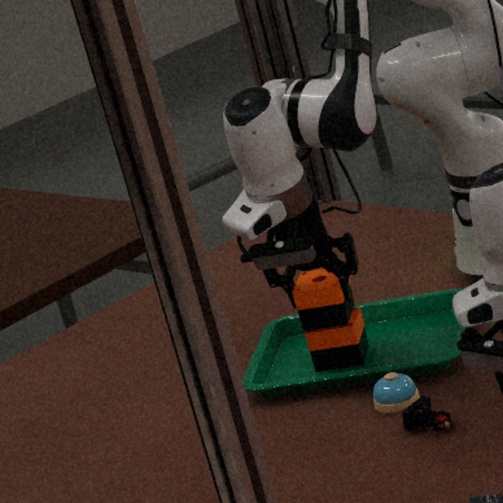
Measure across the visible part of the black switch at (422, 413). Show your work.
Real span ≈ 6.4 cm
Endpoints: (402, 413), (449, 413)
Span in the image = 449 - 402 = 47 px
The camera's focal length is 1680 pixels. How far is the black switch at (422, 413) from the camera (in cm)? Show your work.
Depth = focal length · real span / span in the image = 1680 · 6.4 / 47 = 228.8 cm
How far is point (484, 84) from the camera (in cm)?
257.3
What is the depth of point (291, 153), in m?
2.329
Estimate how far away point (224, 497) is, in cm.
168.0
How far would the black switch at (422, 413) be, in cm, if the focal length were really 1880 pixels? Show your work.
Depth = focal length · real span / span in the image = 1880 · 6.4 / 47 = 256.0 cm
